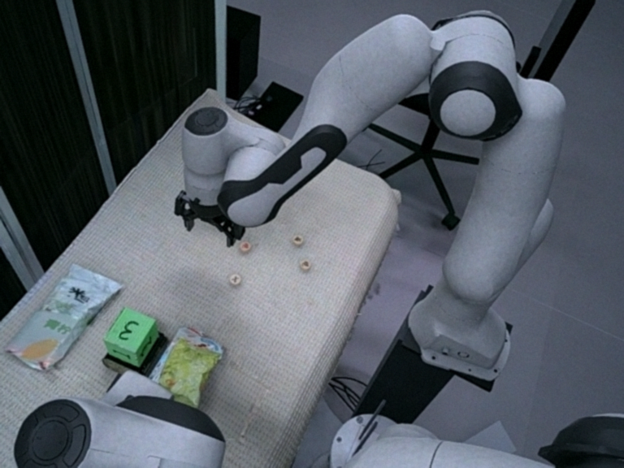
Operator: distance from camera to the black luncheon meat tin at (150, 361)?
[A] 0.539m [B] 1.100m
Robot: [B] 1.100m
Operator: distance camera the green cube at (124, 335)
[A] 2.192m [B] 1.042m
Robot: [B] 1.042m
Operator: I want the depth gap: how far behind the spot at (591, 451) is the white snack bag at (57, 323)?
[A] 1.342m [B] 0.368m [C] 0.703m [D] 2.562m
Robot: [C] 0.703m
Operator: Under 0.2m from the camera, the spot at (39, 412)?
[A] Yes [B] No
Robot: [B] No
Operator: What is the distance between the camera and the spot at (385, 463)?
[A] 0.425m [B] 0.881m
Robot: [A] 0.425m
